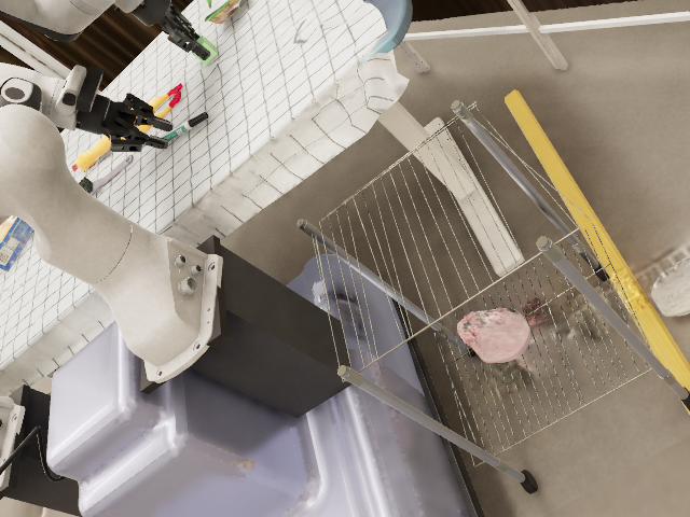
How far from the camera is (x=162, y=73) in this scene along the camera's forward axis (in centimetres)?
164.6

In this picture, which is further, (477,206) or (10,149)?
(477,206)

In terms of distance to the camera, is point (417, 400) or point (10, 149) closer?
point (10, 149)

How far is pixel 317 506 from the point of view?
123.7cm

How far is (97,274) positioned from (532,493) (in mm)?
903

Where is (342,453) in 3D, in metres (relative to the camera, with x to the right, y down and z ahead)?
(-0.005, 0.338, 1.257)

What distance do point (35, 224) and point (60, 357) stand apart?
605 mm

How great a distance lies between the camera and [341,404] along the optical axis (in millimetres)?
1289

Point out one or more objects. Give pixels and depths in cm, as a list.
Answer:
- grey brush (85,183): 155.2 cm
- grey metal rack (562,263): 94.0 cm
- yellow rubber chicken (91,156): 161.9 cm
- pink bag (481,333): 140.2 cm

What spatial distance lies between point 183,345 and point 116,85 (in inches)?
39.48

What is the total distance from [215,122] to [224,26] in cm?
29.9

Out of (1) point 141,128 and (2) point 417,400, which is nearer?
(2) point 417,400

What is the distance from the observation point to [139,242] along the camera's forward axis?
1038 mm

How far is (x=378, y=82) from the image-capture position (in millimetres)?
1150

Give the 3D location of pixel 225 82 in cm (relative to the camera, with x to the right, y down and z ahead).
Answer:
(-23.2, -34.3, 141.3)

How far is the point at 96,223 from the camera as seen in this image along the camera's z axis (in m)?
0.987

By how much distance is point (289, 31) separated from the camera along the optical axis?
1339 millimetres

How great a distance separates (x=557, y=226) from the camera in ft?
4.529
